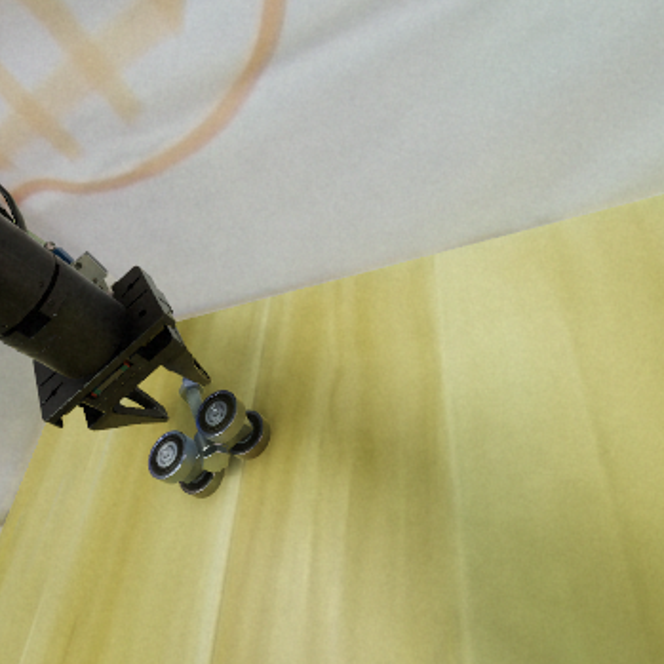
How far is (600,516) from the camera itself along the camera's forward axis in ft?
0.815

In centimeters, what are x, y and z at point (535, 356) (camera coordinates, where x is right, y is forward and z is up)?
(11.3, 30.2, -1.5)

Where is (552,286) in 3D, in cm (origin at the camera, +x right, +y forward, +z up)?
(13.1, 32.3, 2.8)

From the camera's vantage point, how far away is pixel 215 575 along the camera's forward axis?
0.306m

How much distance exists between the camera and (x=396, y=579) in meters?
0.265

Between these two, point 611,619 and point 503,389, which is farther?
point 503,389

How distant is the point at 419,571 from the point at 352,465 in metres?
0.071

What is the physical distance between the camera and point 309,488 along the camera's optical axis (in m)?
0.313

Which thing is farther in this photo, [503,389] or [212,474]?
[212,474]

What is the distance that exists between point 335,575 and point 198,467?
0.118 m

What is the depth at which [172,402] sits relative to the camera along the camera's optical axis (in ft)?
1.345

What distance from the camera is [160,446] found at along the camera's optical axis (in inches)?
12.76

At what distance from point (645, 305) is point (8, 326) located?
34.3 cm

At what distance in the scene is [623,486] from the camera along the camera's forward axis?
0.826ft

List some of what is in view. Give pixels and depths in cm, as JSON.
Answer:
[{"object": "metal roller", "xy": [195, 463], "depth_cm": 32.5}]

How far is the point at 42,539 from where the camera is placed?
0.386m

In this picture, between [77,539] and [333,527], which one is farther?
[77,539]

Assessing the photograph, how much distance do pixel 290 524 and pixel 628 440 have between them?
0.622 feet
